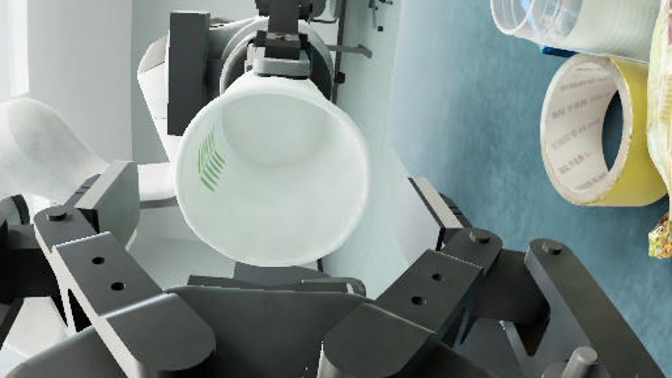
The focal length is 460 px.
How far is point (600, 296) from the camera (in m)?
0.079
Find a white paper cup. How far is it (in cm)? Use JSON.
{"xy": [267, 169], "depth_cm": 23.8}
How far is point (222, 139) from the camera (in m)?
0.230
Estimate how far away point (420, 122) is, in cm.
69.9
